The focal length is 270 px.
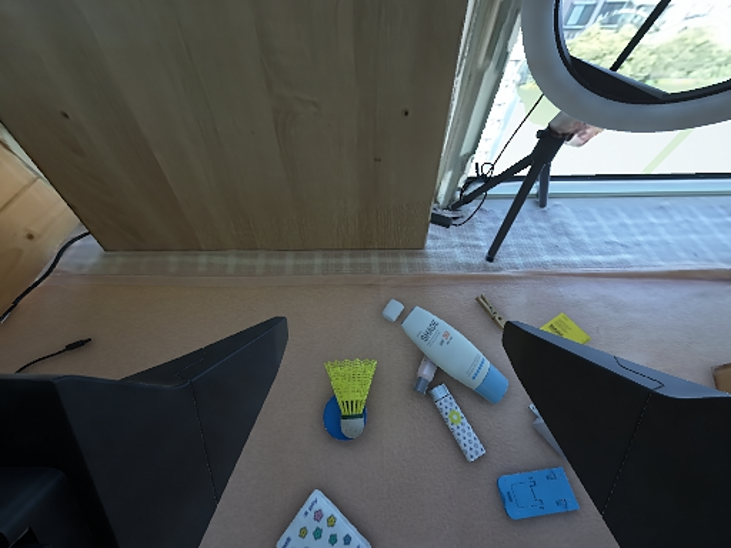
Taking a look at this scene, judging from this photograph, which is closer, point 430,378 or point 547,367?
point 547,367

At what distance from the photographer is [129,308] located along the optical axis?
1.404ft

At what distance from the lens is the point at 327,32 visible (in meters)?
0.290

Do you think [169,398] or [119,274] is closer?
[169,398]

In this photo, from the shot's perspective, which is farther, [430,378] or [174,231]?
[174,231]

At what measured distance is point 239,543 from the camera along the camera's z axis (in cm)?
27.9

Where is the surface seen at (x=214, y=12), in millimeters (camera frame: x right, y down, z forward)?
(-155, -269, 279)

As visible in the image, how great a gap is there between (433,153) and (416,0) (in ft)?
0.504

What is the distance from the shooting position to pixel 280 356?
100 millimetres

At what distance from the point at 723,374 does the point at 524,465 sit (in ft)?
0.985

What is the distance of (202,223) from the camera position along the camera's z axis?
0.446 m

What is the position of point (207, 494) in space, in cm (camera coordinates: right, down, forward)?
(-3.7, 5.2, 6.4)

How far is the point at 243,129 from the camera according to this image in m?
0.352

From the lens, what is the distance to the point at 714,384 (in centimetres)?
36.1

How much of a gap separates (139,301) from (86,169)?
0.202 metres

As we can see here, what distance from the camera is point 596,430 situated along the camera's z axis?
6.8cm

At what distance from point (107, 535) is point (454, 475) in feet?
1.163

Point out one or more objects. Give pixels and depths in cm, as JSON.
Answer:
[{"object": "white patterned cylinder", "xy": [463, 435], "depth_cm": 31.9}, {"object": "white sunscreen bottle", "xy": [436, 336], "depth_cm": 35.3}, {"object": "ring light", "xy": [594, 103], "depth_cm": 30.7}, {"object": "blue rectangular slab", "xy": [547, 495], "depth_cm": 29.3}, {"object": "yellow shuttlecock", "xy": [347, 425], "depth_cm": 30.2}]
